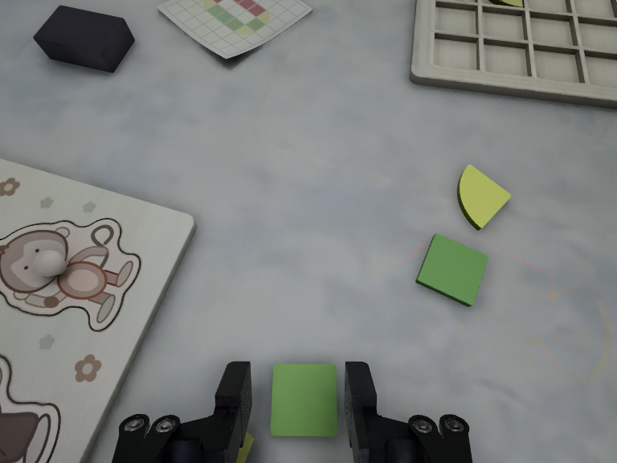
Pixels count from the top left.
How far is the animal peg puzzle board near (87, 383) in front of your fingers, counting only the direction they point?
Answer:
Approx. 1.6cm.
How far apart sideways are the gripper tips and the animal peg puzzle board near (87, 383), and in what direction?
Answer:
Left 8.4cm.
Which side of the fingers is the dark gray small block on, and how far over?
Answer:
Left 13.2cm.
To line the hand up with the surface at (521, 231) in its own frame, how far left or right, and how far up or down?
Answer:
Right 10.7cm, up 4.2cm.
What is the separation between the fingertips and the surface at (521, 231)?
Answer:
Approx. 12.9cm.
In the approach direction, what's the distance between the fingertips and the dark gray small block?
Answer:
Approx. 10.9cm.
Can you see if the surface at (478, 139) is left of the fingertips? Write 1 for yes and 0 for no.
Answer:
0
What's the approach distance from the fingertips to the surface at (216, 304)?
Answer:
Approx. 3.9cm.
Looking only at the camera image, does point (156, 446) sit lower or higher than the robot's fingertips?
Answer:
Lower.
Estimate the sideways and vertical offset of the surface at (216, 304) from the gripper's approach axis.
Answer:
Left 3.7cm, up 1.4cm.
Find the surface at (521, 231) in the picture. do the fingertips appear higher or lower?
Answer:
Lower.
